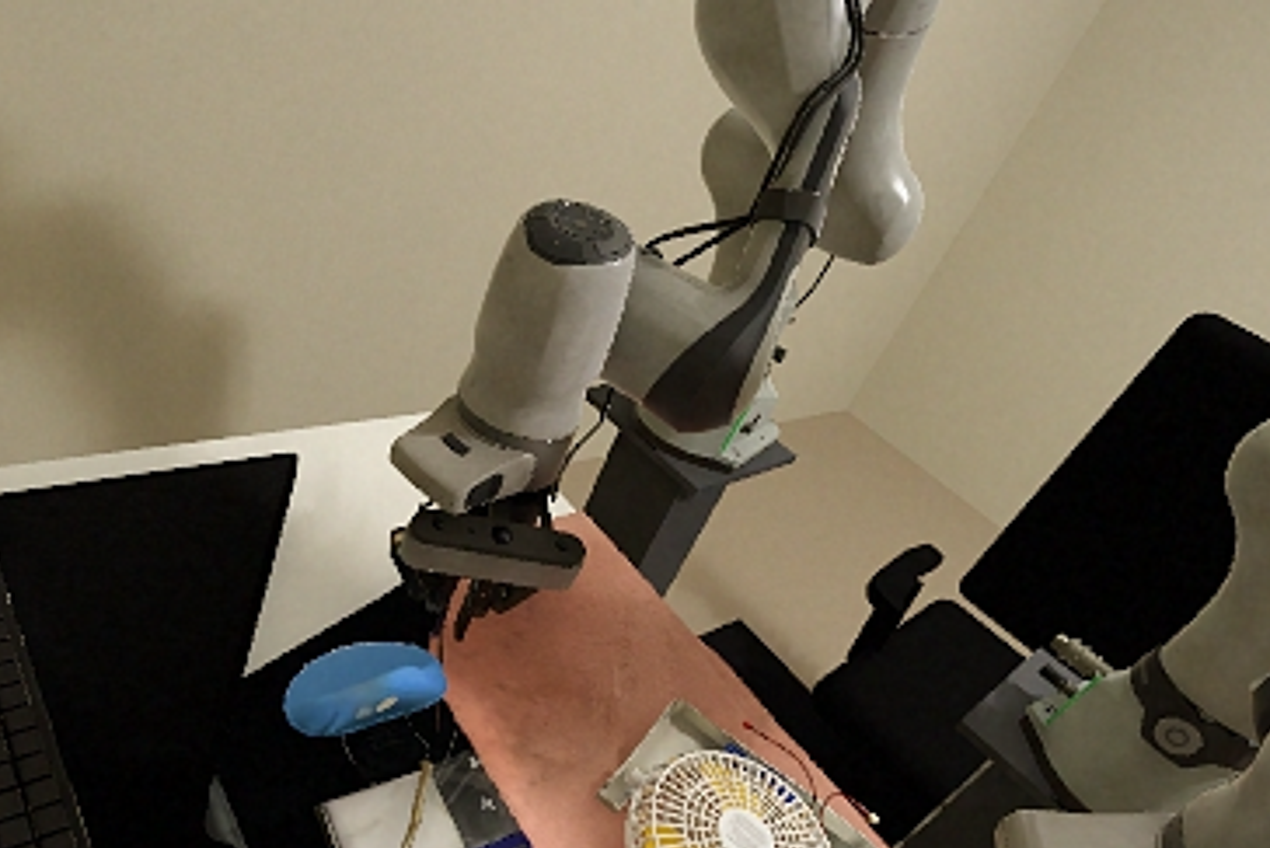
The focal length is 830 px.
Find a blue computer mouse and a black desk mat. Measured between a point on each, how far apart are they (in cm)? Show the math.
Blue computer mouse: at (326, 706), depth ≈ 62.5 cm
Black desk mat: at (144, 567), depth ≈ 69.3 cm
Gap across the image ≈ 19.6 cm
Depth gap = 69.3 − 62.5 = 6.8 cm
Straight-line distance = √(gap across the image² + depth gap²) = √(19.6² + 6.8²) = 20.7 cm
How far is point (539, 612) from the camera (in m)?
0.796
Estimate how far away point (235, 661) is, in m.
0.650
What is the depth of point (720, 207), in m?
0.950
